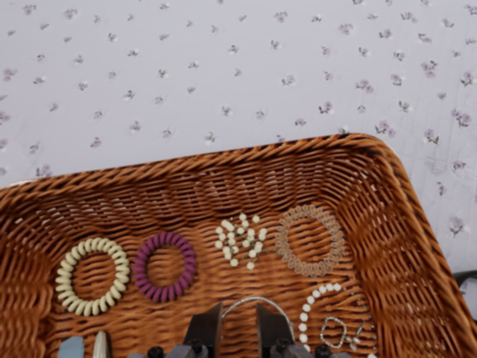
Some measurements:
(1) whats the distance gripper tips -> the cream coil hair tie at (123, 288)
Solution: 9 centimetres
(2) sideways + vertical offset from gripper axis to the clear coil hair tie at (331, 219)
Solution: Right 7 centimetres, up 5 centimetres
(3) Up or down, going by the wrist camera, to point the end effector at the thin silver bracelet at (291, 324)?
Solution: Down
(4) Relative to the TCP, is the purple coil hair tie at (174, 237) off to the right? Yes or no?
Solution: No
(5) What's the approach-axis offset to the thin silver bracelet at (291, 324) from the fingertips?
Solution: 3 centimetres
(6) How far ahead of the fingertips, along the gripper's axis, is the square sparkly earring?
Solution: 3 centimetres
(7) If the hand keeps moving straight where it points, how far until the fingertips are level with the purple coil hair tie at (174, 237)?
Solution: 5 centimetres
